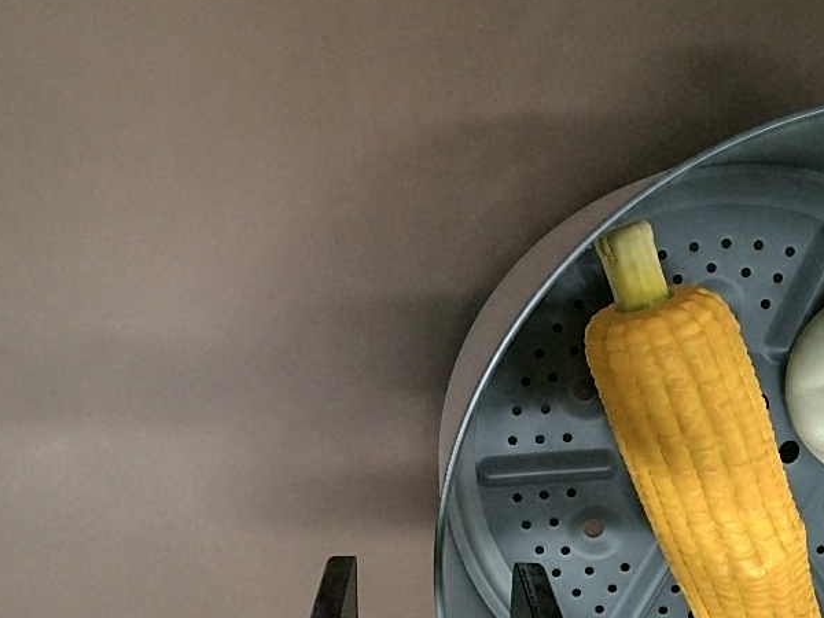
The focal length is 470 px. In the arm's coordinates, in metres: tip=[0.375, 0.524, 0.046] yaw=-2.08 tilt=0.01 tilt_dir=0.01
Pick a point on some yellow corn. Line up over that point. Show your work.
Yellow corn: pixel (690, 436)
Spot straight below the gripper: (431, 441)
Error right in the picture ≈ 0.081 m
Error up in the picture ≈ 0.025 m
Picture right, in the arm's axes = (cos(yaw), sin(yaw)) = (cos(-2.08), sin(-2.08)) = (-0.487, -0.873)
Picture up, in the arm's axes = (-sin(yaw), cos(yaw)) = (0.873, -0.487)
Move = error right × picture right + error up × picture up = 0.081 × (-0.487, -0.873) + 0.025 × (0.873, -0.487) = (-0.018, -0.083) m
Goal = tip + move = (0.375, 0.524) + (-0.018, -0.083) = (0.357, 0.441) m
Distance to move = √((-0.018)² + (-0.083)²) = 0.085 m
Lined up to begin with (within 0.02 m)? 0.085 ≥ 0.02, so no
